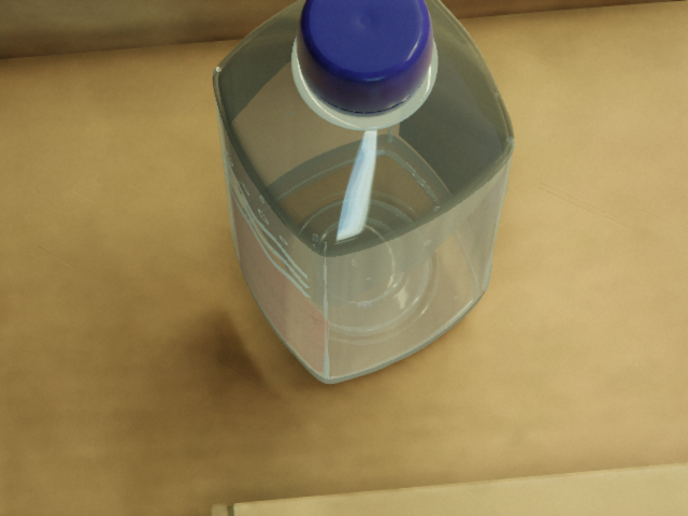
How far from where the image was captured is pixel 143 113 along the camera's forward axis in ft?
2.42

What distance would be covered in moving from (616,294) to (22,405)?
0.17 metres

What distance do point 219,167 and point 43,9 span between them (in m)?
0.07

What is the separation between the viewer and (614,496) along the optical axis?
0.68 m

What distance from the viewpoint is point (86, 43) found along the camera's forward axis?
0.74 metres

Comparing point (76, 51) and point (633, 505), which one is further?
point (76, 51)

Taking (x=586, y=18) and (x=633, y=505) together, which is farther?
(x=586, y=18)

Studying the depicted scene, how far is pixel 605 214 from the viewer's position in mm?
727

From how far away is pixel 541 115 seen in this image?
73.6 centimetres

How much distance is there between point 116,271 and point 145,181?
28 mm

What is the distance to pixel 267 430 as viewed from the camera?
0.71 m

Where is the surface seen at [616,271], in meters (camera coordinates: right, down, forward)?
(0.078, 0.004, 0.722)

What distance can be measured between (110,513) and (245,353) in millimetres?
59

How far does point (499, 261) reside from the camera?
28.45 inches

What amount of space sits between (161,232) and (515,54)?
4.57 inches

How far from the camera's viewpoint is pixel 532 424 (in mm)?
708

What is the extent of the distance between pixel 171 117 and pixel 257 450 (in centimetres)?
10.2

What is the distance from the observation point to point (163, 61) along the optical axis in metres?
0.74

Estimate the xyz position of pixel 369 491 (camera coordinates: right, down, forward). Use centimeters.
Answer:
(0.7, 6.2, 67.6)

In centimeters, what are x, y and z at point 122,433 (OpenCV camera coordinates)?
(-6.2, 4.9, 70.7)
